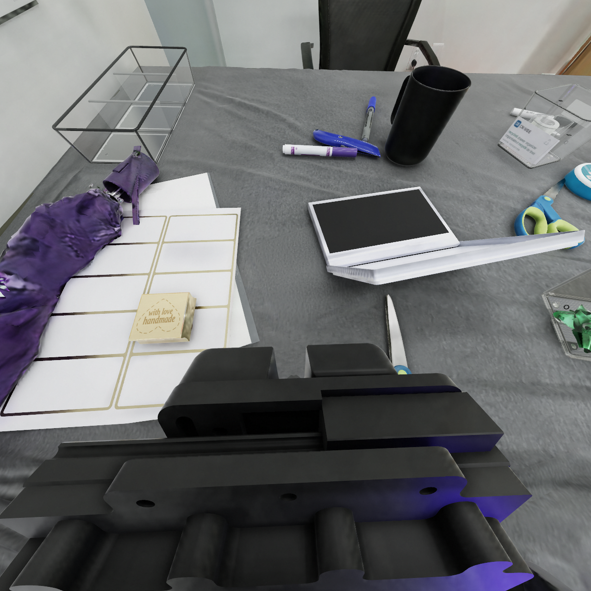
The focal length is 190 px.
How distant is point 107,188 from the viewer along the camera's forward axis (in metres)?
0.287

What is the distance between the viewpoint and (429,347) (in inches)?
8.78

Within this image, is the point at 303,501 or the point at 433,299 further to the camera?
the point at 433,299

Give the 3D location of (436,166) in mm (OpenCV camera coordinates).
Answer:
(261, -240, 361)

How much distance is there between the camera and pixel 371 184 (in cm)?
33.5

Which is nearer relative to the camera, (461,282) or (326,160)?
(461,282)

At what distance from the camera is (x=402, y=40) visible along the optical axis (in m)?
0.885

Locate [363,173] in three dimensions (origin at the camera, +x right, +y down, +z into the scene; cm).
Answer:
(12.0, -21.7, 34.5)

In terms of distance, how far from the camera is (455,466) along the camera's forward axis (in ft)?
0.089

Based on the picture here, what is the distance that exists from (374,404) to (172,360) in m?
0.230

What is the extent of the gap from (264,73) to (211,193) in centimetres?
46.5

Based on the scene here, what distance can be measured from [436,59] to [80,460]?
1458 millimetres

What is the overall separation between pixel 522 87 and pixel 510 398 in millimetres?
803

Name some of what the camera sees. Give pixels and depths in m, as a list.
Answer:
- purple umbrella [42,266]: 0.219 m
- clear plastic box [568,114]: 0.297 m
- wooden block [159,317]: 0.201 m
- clear divided tray [106,125]: 0.375 m
- black cup [419,90]: 0.270 m

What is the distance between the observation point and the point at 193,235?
27.8 centimetres

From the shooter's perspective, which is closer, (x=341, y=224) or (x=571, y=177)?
(x=341, y=224)

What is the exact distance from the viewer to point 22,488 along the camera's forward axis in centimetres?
16.5

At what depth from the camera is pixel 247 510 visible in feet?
0.095
